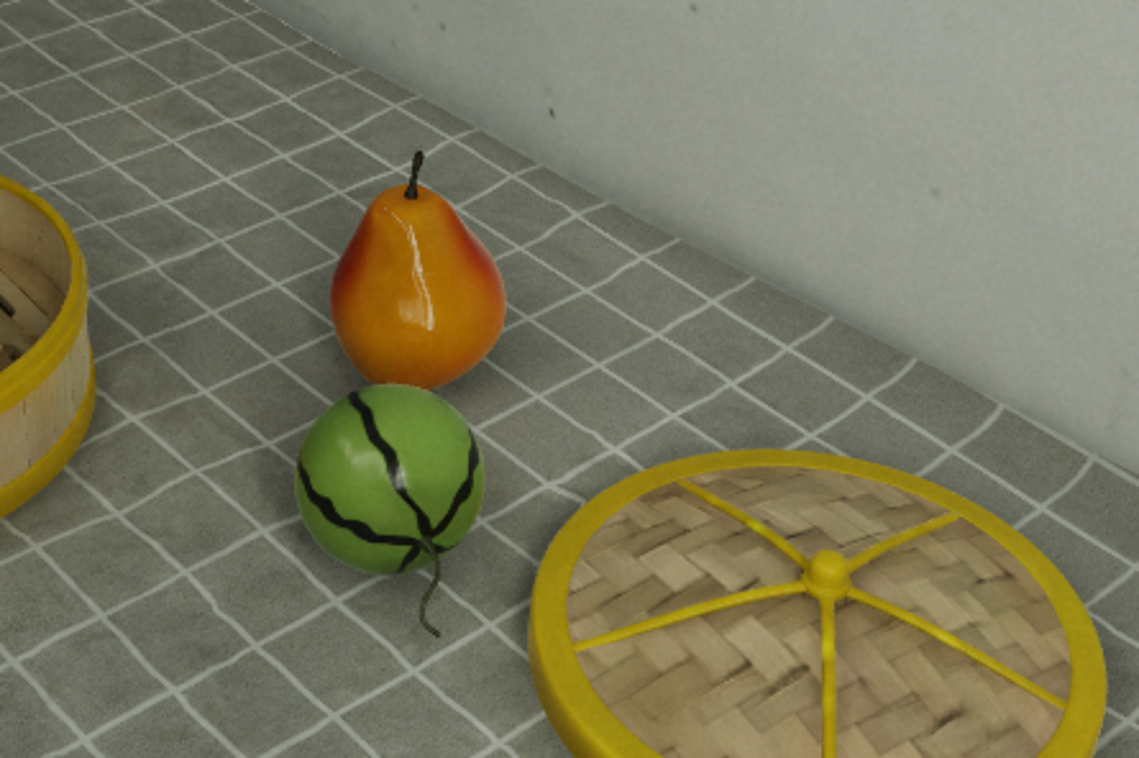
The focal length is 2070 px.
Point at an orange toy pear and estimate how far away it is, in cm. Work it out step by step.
Position in the image: (438, 285)
Edges: (361, 219), (463, 373)
Apparent size = √((463 − 361)² + (373 − 219)²) = 185 px
Physical size ≈ 8.2 cm
Distance from the camera = focal length × physical size / apparent size = 2070 × 8.2 / 185 = 91.8 cm
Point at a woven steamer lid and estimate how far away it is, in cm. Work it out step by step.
Position in the image: (966, 677)
Edges: (532, 596), (1097, 737)
Apparent size = √((1097 − 532)² + (737 − 596)²) = 582 px
Physical size ≈ 21.1 cm
Distance from the camera = focal length × physical size / apparent size = 2070 × 21.1 / 582 = 75.0 cm
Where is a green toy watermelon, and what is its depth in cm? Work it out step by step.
Position in the image: (372, 498)
Edges: (360, 571), (419, 386)
Apparent size = √((419 − 360)² + (571 − 386)²) = 194 px
Physical size ≈ 7.4 cm
Distance from the camera = focal length × physical size / apparent size = 2070 × 7.4 / 194 = 79.0 cm
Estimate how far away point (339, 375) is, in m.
0.935
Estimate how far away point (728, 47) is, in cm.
97.5
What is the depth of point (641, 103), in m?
1.034
